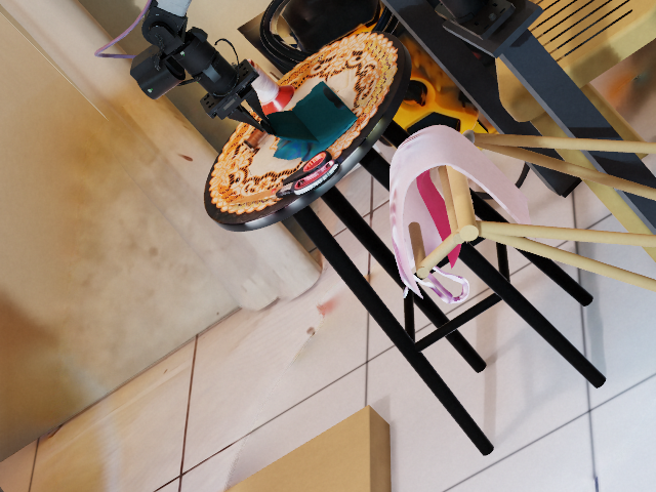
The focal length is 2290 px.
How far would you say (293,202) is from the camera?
11.880ft

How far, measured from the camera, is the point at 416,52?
462.4 cm

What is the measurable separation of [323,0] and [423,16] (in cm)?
37.4

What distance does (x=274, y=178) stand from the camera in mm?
3722

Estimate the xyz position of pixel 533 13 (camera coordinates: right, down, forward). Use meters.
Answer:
(0.312, -0.353, 3.483)

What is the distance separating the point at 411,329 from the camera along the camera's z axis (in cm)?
396.6

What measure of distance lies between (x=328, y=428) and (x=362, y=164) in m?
0.749

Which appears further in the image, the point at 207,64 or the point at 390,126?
the point at 390,126

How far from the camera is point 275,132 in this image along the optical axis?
3696 mm

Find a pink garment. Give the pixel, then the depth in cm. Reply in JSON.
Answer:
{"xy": [463, 159], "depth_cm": 334.2}

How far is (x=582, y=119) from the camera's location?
3.652 meters

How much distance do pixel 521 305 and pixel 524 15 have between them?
57.7 cm

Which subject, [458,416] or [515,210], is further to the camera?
[458,416]

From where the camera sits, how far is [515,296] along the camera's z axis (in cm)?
384.6

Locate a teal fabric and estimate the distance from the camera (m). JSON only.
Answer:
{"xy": [301, 126], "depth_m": 3.733}

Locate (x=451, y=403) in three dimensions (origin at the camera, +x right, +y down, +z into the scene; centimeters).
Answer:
(21.3, 27.2, 396.3)

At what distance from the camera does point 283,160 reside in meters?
3.746

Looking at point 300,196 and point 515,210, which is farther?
point 300,196

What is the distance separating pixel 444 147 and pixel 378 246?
70.3 cm
